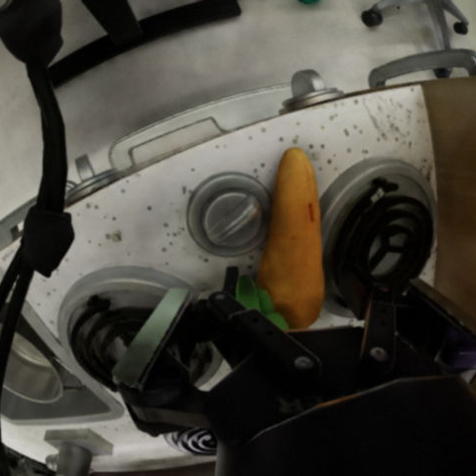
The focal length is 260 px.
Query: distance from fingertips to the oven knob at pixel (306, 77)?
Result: 0.15 metres
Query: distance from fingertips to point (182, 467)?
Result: 0.37 metres
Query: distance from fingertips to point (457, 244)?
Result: 0.16 metres
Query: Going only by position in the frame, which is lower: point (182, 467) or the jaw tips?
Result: point (182, 467)
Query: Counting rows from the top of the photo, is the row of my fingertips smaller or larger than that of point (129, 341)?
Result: smaller
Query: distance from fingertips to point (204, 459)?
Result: 0.33 metres
